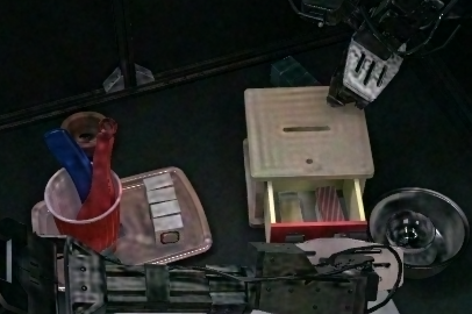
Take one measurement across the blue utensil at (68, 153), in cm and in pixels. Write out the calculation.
True size ≈ 9.2 cm
Edge pixels: (54, 129), (90, 190)
Size in the image = √((90 - 54)² + (190 - 129)²) = 71 px
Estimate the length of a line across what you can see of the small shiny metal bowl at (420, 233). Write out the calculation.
True size ≈ 6.1 cm
Edge pixels: (385, 232), (435, 232)
Size in the image = 435 - 385 = 50 px
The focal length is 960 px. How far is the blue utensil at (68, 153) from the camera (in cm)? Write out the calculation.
Distance = focal length × true size / size in the image = 960 × 9.2 / 71 = 124.4 cm
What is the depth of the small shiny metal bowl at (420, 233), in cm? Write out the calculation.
Distance = focal length × true size / size in the image = 960 × 6.1 / 50 = 117.1 cm
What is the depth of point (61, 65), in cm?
135.9
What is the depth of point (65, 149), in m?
1.170
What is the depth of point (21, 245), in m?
0.850
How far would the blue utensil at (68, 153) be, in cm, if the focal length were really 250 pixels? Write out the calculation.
Distance = focal length × true size / size in the image = 250 × 9.2 / 71 = 32.4 cm
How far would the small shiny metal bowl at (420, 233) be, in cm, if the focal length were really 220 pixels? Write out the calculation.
Distance = focal length × true size / size in the image = 220 × 6.1 / 50 = 26.8 cm
